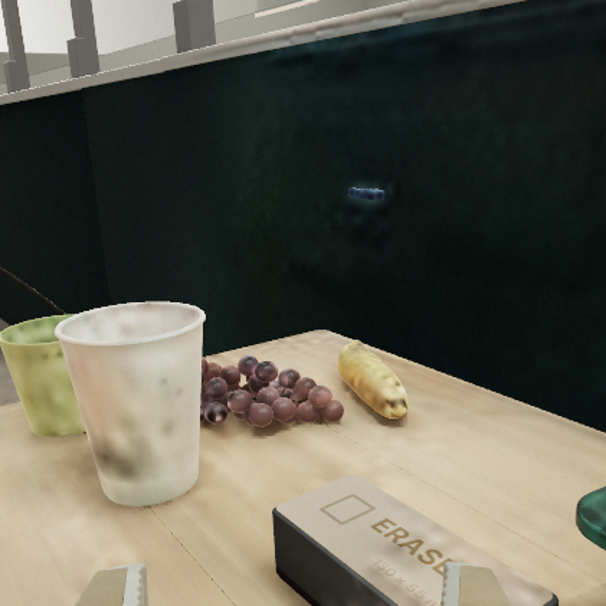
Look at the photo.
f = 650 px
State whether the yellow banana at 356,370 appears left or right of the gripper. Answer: right
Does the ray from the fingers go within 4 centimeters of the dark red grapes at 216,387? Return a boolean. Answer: False
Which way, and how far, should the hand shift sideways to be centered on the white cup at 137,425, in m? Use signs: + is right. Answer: -0.095
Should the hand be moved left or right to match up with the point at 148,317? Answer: left
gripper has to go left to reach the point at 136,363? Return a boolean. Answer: True
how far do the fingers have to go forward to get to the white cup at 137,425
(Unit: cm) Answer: 18.0
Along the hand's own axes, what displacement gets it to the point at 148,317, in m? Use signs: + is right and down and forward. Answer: (-0.103, -0.079, 0.242)
